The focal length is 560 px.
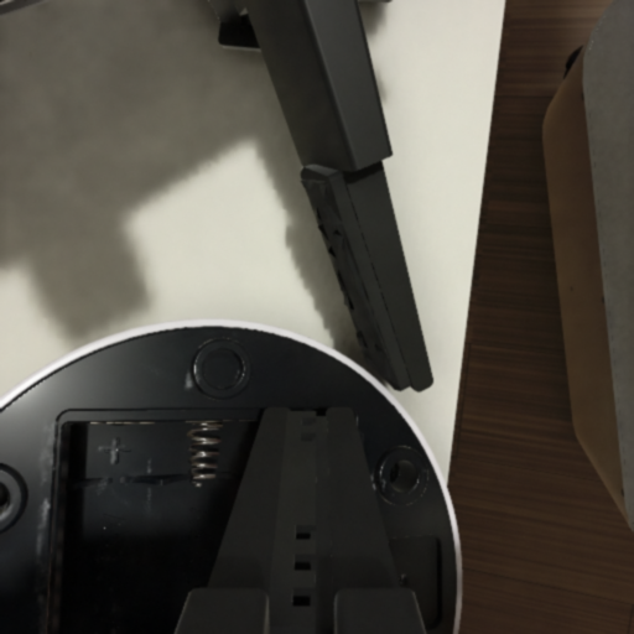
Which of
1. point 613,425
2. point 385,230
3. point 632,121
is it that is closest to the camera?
point 385,230

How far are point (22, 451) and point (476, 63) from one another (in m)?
0.10

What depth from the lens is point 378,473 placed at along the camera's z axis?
9.3cm

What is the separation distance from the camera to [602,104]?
19.05 inches

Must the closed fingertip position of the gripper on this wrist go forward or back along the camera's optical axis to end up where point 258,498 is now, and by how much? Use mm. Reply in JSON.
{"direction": "back", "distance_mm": 21}

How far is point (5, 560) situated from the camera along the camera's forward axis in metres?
0.07

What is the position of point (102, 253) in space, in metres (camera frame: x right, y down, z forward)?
(-0.052, -0.015, 0.134)

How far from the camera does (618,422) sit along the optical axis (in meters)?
0.51

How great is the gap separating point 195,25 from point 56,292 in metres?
0.07

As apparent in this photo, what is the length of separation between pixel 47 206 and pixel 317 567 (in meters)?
0.12

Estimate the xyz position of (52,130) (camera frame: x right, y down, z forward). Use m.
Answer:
(-0.063, -0.045, 0.134)

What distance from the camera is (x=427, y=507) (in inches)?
3.80

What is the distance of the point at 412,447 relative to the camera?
9.7 cm

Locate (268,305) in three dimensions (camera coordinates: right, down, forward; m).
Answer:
(-0.011, -0.003, 0.125)

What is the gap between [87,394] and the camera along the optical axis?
3.13 inches

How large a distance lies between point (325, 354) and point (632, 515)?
0.54 meters

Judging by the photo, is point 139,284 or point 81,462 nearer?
point 81,462

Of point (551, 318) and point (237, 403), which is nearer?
point (237, 403)

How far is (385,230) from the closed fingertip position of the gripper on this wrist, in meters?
0.04

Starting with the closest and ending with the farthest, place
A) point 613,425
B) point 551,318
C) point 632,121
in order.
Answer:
point 632,121, point 613,425, point 551,318

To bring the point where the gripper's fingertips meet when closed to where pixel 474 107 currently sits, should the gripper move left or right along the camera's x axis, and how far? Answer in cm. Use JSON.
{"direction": "right", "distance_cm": 3.2}

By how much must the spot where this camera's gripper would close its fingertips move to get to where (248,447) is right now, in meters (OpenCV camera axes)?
(-0.012, 0.004, 0.022)

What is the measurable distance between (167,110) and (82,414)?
0.247ft

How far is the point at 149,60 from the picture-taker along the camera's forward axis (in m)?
0.12

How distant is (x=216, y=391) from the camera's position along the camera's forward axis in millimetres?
84

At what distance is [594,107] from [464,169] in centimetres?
45.7
